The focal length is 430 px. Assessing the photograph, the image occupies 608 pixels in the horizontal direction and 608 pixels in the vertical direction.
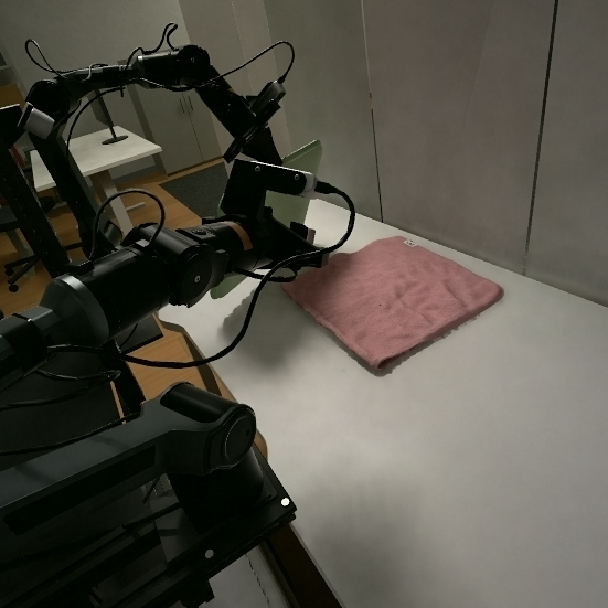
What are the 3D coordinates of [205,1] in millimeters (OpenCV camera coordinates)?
(-369, -1134, 1550)

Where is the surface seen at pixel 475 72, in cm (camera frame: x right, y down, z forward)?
(30.1, -40.9, 75.0)

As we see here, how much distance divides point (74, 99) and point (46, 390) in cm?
53.2

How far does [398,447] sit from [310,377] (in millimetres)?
189

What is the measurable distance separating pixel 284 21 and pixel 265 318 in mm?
809

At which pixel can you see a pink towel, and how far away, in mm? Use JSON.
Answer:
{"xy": [416, 307], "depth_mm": 800}

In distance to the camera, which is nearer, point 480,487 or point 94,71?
point 480,487

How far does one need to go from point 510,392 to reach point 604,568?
229mm

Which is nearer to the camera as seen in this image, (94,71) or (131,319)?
(131,319)

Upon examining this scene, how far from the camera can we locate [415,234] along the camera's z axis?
106.9 centimetres

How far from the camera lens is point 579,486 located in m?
0.502

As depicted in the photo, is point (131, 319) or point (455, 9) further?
point (455, 9)

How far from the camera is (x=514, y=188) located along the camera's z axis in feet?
2.579

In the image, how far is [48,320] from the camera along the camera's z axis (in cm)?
26.9

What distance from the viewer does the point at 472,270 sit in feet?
2.885

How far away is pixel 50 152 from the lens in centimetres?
76.5

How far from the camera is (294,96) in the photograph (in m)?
1.221

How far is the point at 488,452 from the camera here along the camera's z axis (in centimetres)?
55.3
